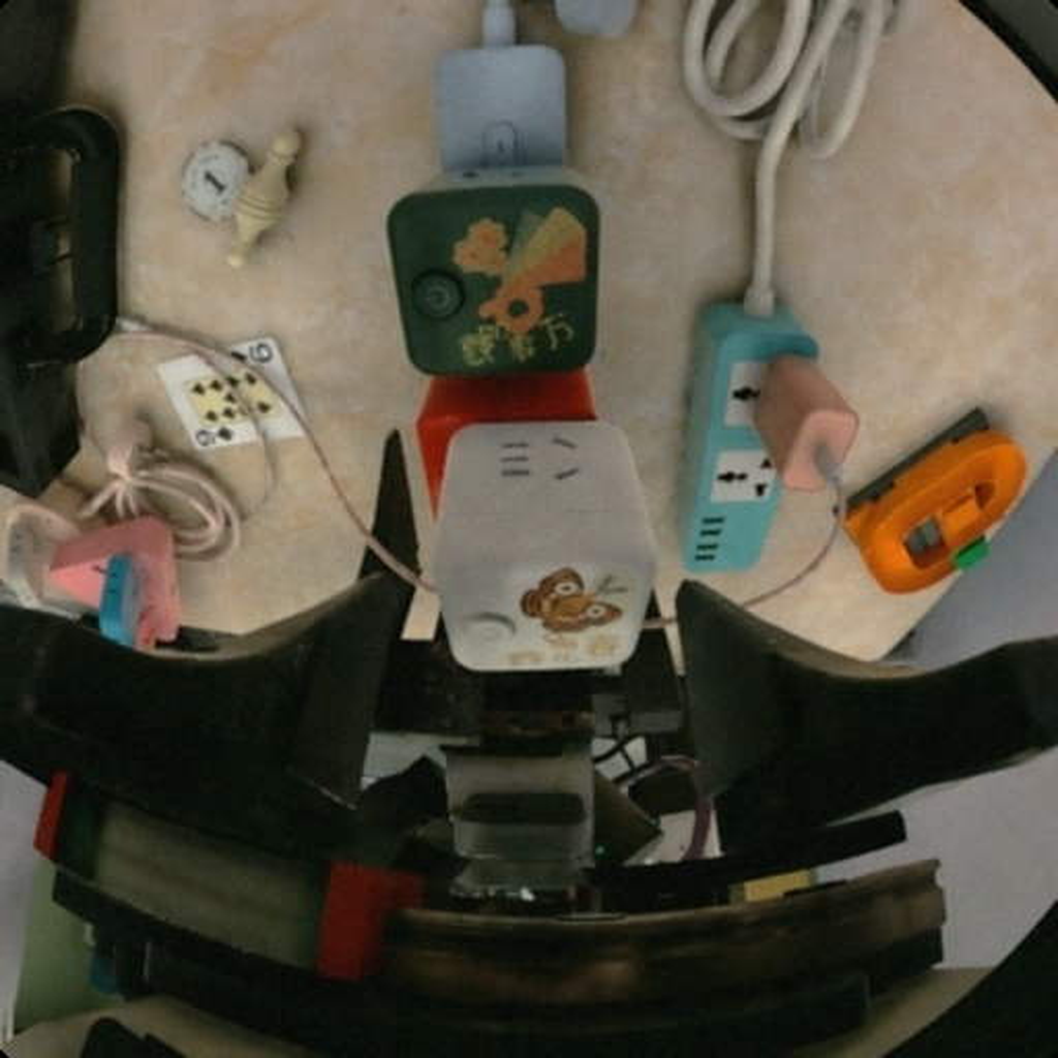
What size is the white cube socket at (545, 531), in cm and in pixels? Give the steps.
Physical size ≈ 7.6 cm
Opposite edges: (545, 421), (545, 668)
Size in the image = 668 - 421 = 247 px
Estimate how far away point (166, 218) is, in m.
0.171
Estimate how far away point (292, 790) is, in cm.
8.6
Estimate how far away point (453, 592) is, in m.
0.126
